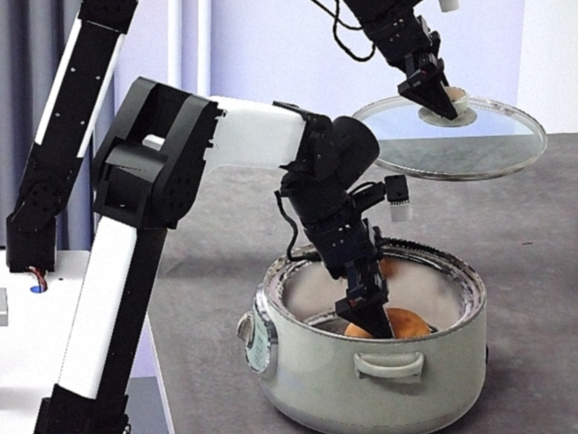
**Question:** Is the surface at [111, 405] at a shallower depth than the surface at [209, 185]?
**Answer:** yes

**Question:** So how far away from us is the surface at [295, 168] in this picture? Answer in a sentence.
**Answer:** From where the picture was taken, the surface at [295, 168] is about 2.12 m away.

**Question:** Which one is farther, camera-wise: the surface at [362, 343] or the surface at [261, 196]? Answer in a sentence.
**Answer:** In terms of distance to the camera, between the surface at [362, 343] and the surface at [261, 196] the larger belongs to the surface at [261, 196].

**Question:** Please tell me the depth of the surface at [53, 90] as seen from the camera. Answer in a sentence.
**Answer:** The photo places the surface at [53, 90] at a depth of 2.44 m.

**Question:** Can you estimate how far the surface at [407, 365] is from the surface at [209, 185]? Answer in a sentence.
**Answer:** The segment joining the surface at [209, 185] and the surface at [407, 365] has a length of 0.72 m.

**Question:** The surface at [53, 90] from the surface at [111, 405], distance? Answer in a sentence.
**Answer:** A string stretched from the surface at [53, 90] to the surface at [111, 405] would measure 0.58 m.

